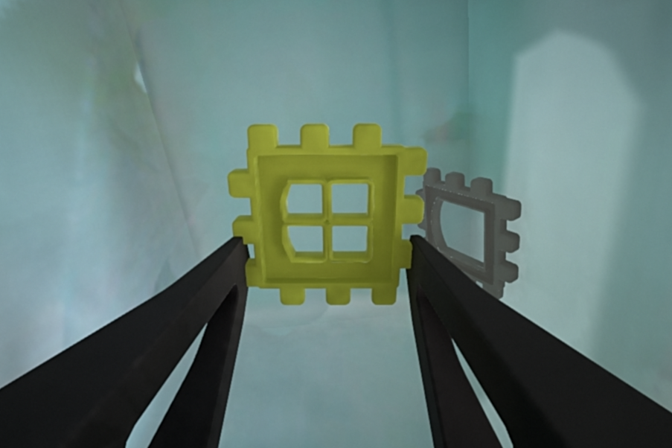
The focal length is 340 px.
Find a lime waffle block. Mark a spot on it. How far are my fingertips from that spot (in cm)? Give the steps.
Where the fingertips would meet: pixel (327, 250), depth ≈ 10.5 cm
Lime waffle block: pixel (363, 157), depth ≈ 9.5 cm
Forward = object depth − fingertip depth = 9.5 − 10.5 = -1.0 cm
Right of the fingertips ≈ 1.0 cm
Down from the fingertips ≈ -2.8 cm
Straight-line distance = √(forward² + right² + down²) = √((-1.0)² + 1.0² + (-2.8)²) = 3.1 cm
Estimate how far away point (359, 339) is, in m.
0.19
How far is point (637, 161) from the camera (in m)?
0.08
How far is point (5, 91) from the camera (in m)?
0.10
